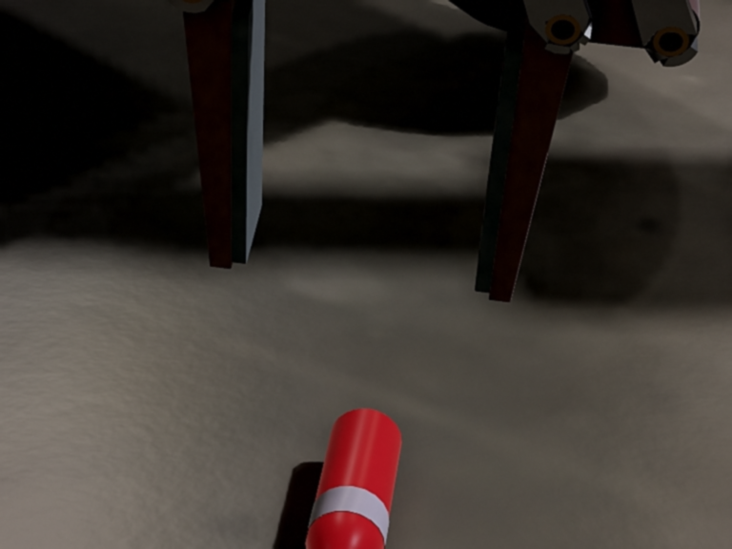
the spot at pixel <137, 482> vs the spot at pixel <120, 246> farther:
The spot at pixel <120, 246>
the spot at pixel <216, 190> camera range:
32.9 centimeters
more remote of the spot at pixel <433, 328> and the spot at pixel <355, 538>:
The spot at pixel <433, 328>
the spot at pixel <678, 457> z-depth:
43.4 centimeters
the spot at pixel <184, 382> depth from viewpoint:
45.0 centimeters
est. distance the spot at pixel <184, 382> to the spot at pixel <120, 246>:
7.4 centimeters
